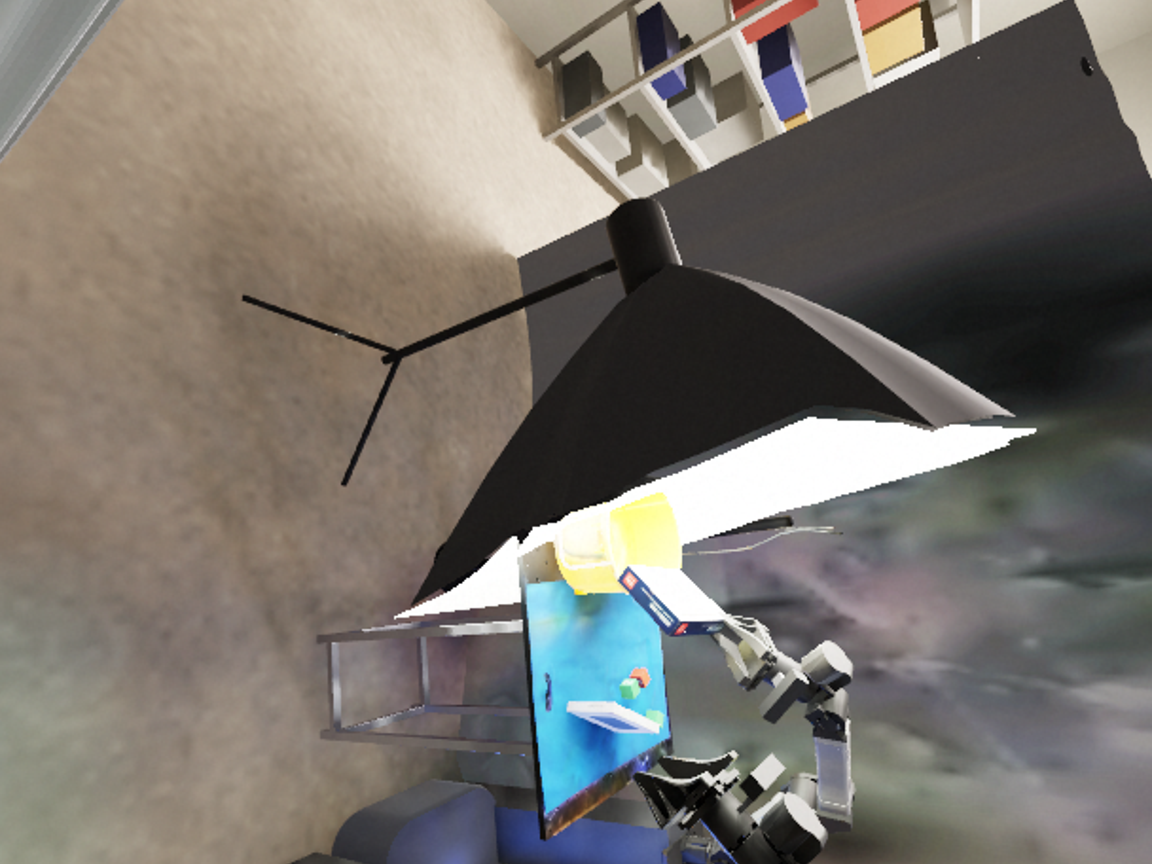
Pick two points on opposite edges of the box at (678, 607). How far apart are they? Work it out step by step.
True size ≈ 16.9 cm
Edge pixels: (635, 564), (705, 634)
Apparent size = √((705 − 635)² + (634 − 564)²) = 99 px
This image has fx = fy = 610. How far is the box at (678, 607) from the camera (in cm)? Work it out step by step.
Distance = focal length × true size / apparent size = 610 × 16.9 / 99 = 104.1 cm
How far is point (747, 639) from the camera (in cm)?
102.5
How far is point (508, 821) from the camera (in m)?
1.576
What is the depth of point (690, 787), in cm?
82.2
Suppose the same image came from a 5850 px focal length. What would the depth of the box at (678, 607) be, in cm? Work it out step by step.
Distance = focal length × true size / apparent size = 5850 × 16.9 / 99 = 998.6 cm
